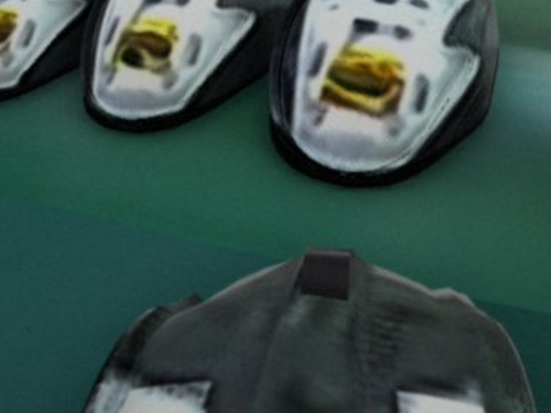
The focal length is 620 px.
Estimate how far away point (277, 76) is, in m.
0.190
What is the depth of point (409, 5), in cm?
18.5
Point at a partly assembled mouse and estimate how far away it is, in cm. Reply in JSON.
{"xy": [359, 96], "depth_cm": 17.2}
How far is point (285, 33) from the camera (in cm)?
19.5
